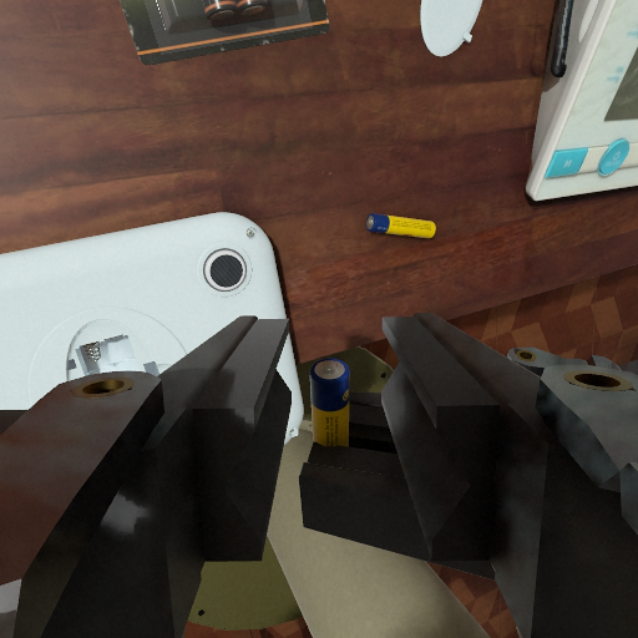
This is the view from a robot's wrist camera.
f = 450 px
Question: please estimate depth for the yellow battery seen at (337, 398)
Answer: 0.113 m

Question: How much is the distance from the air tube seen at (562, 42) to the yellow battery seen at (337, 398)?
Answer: 0.258 m

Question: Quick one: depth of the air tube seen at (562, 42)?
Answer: 0.250 m

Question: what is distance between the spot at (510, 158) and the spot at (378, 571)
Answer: 0.422 m

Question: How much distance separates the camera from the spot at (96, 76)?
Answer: 0.189 m

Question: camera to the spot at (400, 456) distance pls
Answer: 0.082 m

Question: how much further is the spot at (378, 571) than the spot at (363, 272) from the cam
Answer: 0.212 m

